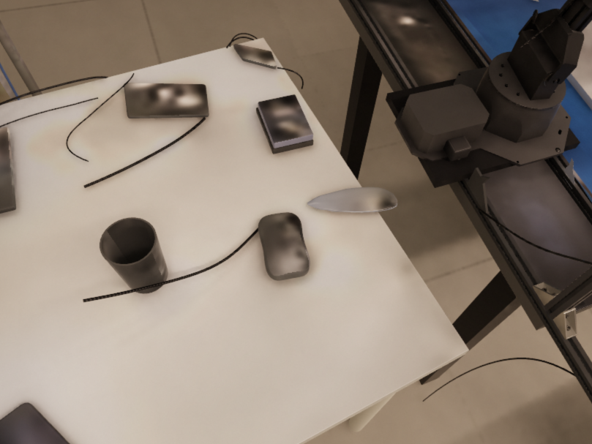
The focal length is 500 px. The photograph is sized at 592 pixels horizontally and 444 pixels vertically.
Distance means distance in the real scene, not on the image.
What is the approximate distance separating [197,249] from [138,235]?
0.087 m

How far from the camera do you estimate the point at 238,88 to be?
0.865 m

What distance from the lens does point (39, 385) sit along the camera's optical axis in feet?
2.058

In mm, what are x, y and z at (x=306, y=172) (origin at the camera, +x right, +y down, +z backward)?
(17, -78, -784)

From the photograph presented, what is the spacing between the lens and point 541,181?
76.5cm

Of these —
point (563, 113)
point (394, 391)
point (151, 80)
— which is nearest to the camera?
point (394, 391)

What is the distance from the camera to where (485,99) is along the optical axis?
744 mm

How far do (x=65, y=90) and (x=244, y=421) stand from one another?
595 mm

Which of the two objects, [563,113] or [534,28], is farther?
[563,113]

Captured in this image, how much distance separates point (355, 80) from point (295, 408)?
2.659 feet

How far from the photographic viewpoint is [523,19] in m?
0.961

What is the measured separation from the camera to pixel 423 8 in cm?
96.5

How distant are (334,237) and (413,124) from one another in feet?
0.673

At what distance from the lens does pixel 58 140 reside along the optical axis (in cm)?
80.0

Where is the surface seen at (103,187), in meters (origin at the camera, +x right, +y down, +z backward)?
(-0.274, -0.051, -0.761)

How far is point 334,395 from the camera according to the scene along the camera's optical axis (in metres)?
0.623

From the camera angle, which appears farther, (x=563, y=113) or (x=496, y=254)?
(x=563, y=113)
